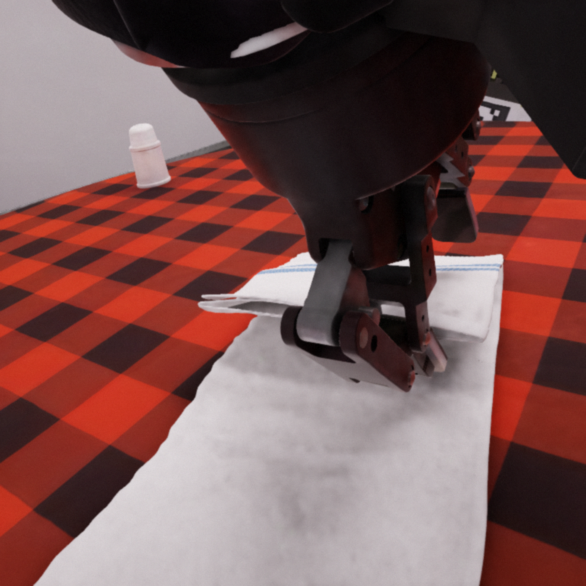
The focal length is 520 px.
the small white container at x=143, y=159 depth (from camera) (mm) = 638
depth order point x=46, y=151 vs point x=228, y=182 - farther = point x=46, y=151
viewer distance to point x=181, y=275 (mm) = 403
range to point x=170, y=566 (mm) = 180
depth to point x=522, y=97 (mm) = 78
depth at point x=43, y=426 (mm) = 265
